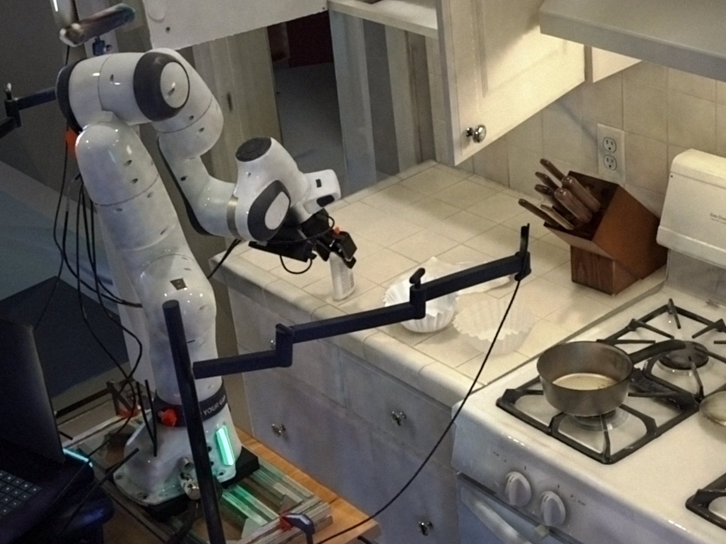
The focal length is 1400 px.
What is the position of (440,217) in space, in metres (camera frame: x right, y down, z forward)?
(0.164, -0.116, 2.986)

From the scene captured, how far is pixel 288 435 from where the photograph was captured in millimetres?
2984

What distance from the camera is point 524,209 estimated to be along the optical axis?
2.975 metres

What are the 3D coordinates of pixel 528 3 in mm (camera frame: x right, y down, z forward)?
(254, -413, 2155)

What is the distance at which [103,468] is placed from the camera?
244.3 centimetres

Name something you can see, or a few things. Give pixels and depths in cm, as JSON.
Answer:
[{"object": "saucepan", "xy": [575, 379], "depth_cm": 235.1}, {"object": "burner grate", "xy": [641, 384], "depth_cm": 236.4}]

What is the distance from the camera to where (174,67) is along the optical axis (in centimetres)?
209.2

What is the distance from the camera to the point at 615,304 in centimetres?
259.1

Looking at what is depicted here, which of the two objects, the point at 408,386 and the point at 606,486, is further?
the point at 408,386

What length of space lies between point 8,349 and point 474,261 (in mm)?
1070

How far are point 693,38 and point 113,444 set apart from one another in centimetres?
127.3

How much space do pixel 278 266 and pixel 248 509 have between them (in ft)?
2.284

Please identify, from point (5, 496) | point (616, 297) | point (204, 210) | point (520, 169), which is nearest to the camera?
point (5, 496)

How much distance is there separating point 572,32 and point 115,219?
0.743 m

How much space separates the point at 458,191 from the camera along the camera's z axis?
3088 mm

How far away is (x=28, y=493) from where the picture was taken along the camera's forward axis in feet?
6.743

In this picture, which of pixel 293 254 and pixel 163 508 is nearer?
pixel 163 508

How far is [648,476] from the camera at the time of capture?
7.017 ft
